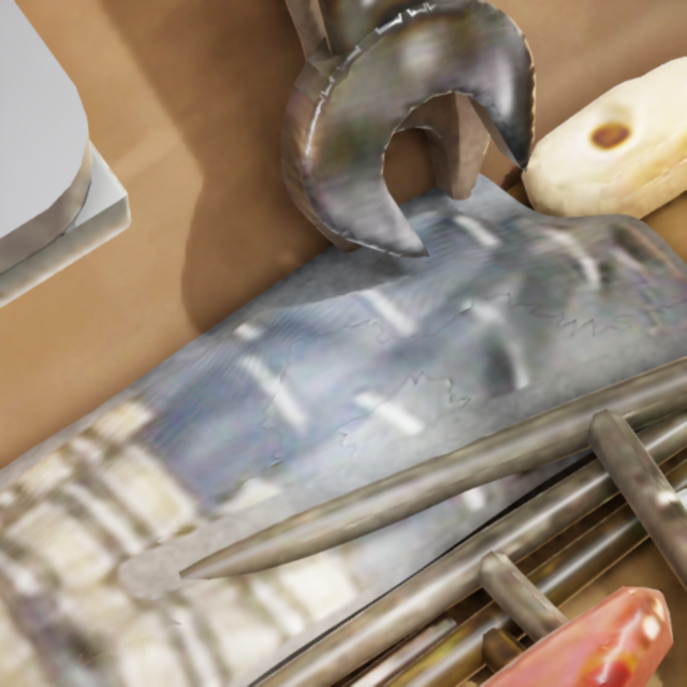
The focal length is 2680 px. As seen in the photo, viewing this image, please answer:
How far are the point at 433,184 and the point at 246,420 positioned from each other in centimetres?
8.4

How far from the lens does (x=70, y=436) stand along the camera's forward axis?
1.985 ft

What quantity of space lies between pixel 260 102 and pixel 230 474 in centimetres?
8.5

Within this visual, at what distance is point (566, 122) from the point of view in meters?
0.635

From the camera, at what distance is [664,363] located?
0.579 meters

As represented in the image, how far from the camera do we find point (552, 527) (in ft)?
1.842

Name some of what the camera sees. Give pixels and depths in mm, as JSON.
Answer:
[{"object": "large wrench", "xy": [392, 45], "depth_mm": 562}]

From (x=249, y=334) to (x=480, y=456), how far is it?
0.072m

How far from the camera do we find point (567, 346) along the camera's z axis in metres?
0.581

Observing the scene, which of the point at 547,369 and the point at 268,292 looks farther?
the point at 268,292

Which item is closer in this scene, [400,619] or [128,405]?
[400,619]

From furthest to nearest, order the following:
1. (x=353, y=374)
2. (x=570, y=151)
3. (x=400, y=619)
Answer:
1. (x=570, y=151)
2. (x=353, y=374)
3. (x=400, y=619)

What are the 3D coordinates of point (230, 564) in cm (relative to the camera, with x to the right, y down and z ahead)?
(-2.4, 4.6, 56.0)

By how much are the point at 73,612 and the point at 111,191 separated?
410 millimetres

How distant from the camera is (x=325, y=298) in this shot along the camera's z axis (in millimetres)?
608

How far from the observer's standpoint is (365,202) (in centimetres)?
58.1

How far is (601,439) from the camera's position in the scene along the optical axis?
56.4cm

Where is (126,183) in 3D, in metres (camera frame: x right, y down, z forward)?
(-0.048, -0.035, 0.589)
